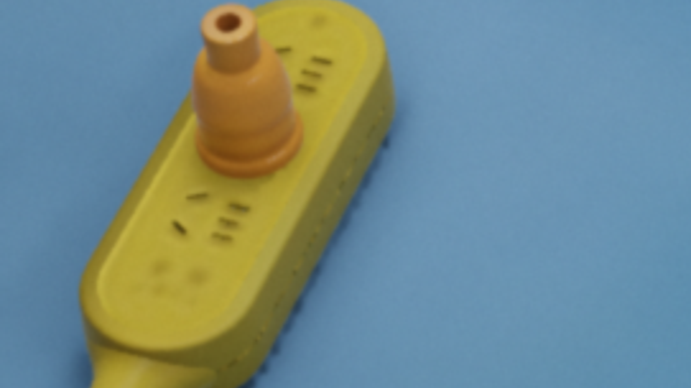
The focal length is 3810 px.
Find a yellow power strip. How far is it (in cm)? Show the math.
Position in the image: (215, 307)
Opposite edges: (140, 174), (313, 269)
Size in pixels = √((313 − 140)² + (269 − 174)²) = 197 px
Physical size ≈ 6.3 cm
Distance from the camera = focal length × physical size / size in pixels = 3810 × 6.3 / 197 = 121.8 cm
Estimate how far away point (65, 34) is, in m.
1.304
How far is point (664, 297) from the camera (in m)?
1.217
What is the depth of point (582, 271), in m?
1.225
